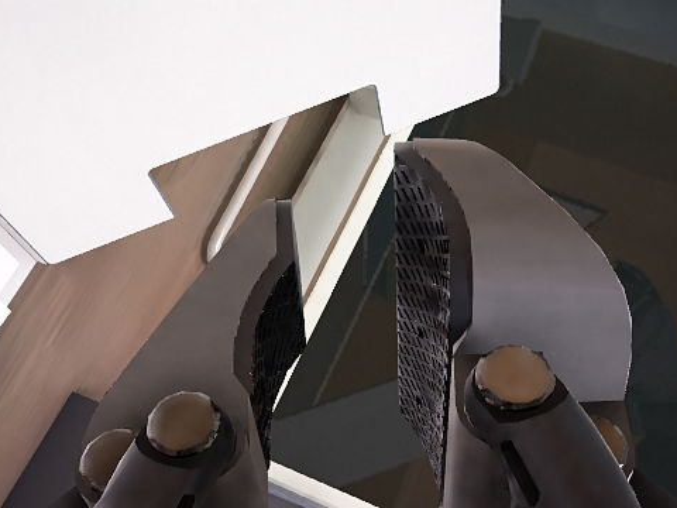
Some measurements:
[request] Is point 333,278 or point 272,220 the nearer one?
1: point 272,220
2: point 333,278
[reply] 1
[request] Based on this photo, what's the distance between point 470,54 and point 114,416?
1: 131.2 centimetres
2: 63.2 centimetres
3: 30.4 centimetres
[reply] 3
[request] Which sits closer to the camera, point 232,86 or point 114,416, in this frame?
1: point 114,416
2: point 232,86
[reply] 1
[request] Check: point 491,343 nearer than 6 centimetres to camera?
1: Yes
2: No
[reply] 2
[request] Let me check the distance from point 491,343 to point 333,278.
1: 25.7 centimetres
2: 43.4 centimetres
3: 15.2 centimetres
[reply] 2
[request] Which is farther out, point 470,54 or point 405,222?
1: point 470,54
2: point 405,222
[reply] 1
